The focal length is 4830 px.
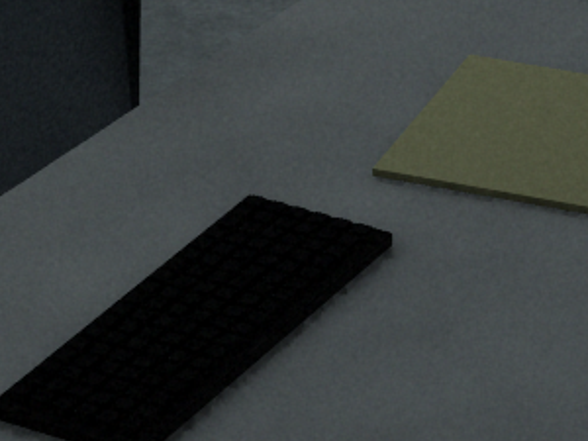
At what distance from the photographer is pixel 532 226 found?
3.73 m

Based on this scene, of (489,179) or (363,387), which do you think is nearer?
(363,387)

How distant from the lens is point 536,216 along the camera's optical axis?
374.1 centimetres

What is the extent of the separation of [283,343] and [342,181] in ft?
0.83

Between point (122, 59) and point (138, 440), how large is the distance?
887mm

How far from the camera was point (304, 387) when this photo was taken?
11.570ft

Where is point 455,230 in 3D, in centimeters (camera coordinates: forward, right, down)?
(372.6, 12.5, 0.8)

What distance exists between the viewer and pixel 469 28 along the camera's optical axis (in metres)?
4.03

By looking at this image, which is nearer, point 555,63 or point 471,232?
point 471,232

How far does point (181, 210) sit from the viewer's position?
3765 mm

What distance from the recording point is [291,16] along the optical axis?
4055mm

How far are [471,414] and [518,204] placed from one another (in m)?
0.32

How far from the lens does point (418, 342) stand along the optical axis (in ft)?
11.74

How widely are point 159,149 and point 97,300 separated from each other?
24.3 centimetres

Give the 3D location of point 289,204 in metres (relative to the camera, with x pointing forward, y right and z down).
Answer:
(3.769, -0.004, -0.012)

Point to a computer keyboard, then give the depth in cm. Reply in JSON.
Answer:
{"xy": [77, 392], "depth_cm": 348.9}

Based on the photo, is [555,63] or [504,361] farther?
[555,63]

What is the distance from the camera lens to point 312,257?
12.000 feet
